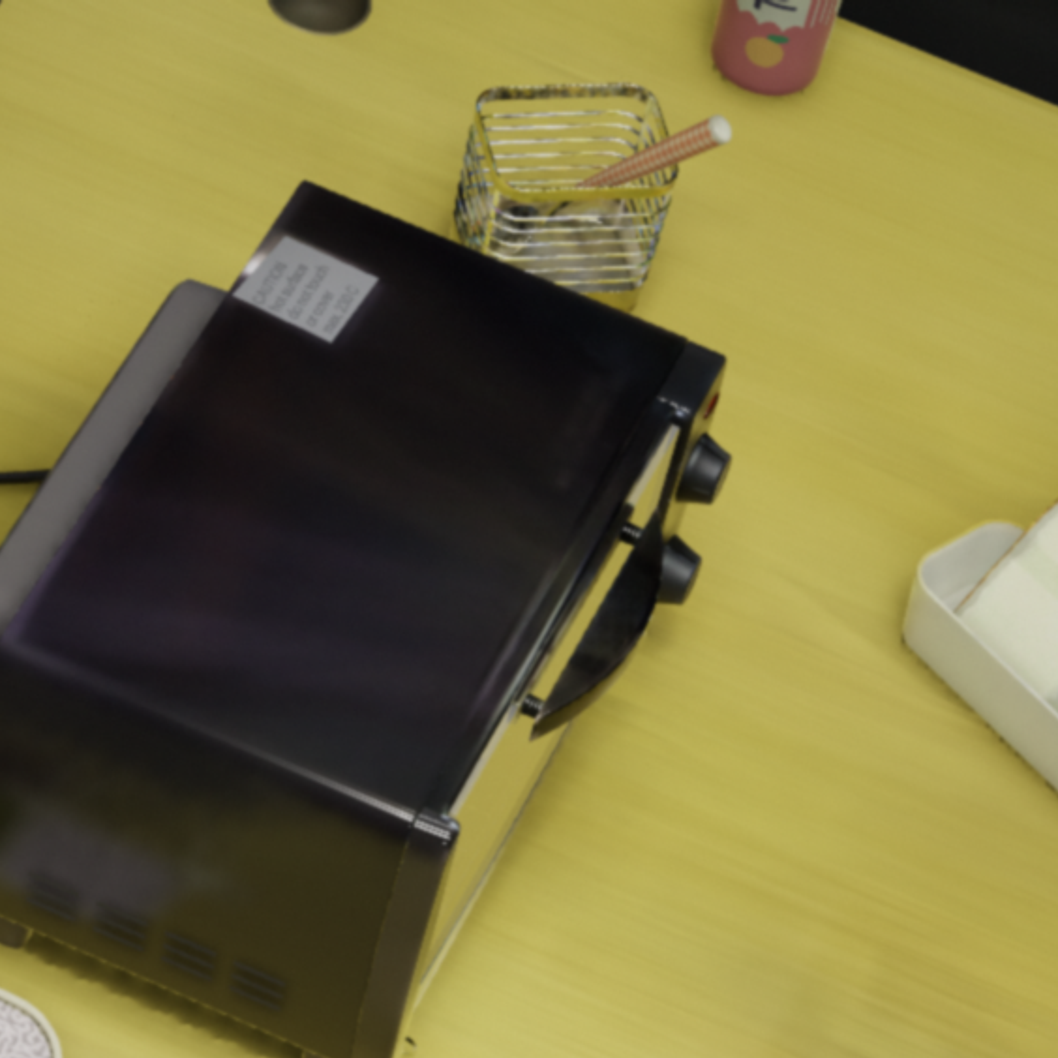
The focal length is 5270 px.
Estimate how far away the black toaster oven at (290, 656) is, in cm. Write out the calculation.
True size ≈ 38.8 cm
Edges: (108, 962), (522, 270)
Size in pixels = √((522 − 108)² + (962 − 270)²) = 806 px
Depth = focal length × true size ÷ size in pixels = 5270 × 38.8 ÷ 806 = 253.7 cm
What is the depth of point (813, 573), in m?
2.70
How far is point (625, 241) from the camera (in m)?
2.74
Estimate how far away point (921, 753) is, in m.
2.64
